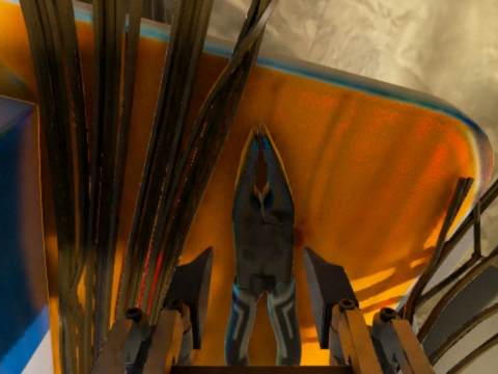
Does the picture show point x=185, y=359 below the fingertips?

Yes.

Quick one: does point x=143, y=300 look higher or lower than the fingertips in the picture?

Lower.

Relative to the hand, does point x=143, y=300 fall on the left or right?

Left.

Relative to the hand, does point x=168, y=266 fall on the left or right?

Left.

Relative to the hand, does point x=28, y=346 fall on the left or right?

Left.

